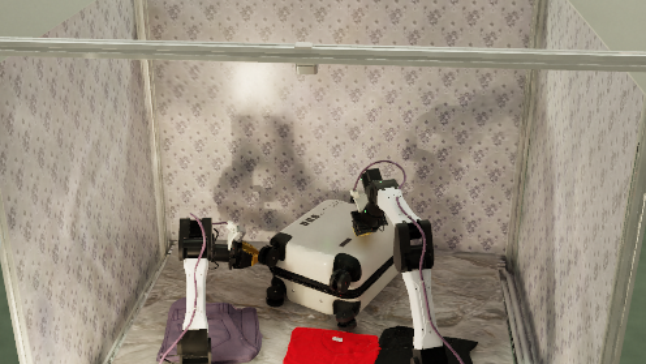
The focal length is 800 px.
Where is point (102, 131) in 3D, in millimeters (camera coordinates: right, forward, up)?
(-615, 2221, 141)

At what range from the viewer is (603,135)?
1715mm

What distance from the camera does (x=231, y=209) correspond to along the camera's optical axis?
2792mm

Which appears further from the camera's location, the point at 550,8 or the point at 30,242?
the point at 550,8

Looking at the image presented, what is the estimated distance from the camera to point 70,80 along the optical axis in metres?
1.990

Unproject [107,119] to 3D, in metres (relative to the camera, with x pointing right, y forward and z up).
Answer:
(-0.611, 2.259, 0.177)

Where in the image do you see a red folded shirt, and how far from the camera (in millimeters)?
[344, 355], 2232 millimeters

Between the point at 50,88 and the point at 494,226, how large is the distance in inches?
60.51

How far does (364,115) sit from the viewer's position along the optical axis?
102.52 inches

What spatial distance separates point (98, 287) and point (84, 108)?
0.511 meters

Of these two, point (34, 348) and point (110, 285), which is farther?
point (110, 285)

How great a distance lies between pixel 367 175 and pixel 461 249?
24.40 inches

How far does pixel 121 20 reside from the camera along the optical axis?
2346 millimetres

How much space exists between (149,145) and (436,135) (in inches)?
37.36

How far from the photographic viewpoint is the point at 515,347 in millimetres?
2378

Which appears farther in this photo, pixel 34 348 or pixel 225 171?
pixel 225 171

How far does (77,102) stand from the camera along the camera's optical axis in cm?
203.8

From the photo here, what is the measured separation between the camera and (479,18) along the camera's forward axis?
243.4cm
